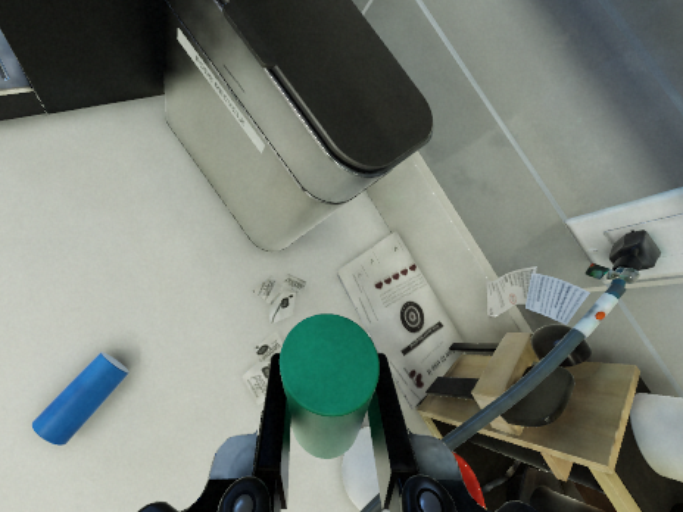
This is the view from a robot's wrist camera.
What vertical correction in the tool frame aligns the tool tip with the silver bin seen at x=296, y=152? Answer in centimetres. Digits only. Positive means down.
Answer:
-5.4
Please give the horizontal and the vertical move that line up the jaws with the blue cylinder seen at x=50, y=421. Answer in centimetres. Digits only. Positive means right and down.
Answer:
-20.5, +13.7
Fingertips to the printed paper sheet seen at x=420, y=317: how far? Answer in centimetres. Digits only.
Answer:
35.8
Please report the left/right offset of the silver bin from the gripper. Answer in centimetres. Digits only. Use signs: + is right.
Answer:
-1.6
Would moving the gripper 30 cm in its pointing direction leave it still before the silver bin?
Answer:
No
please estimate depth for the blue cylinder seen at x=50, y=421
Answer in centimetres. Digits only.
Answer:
22.7
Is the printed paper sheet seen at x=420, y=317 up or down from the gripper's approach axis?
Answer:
down
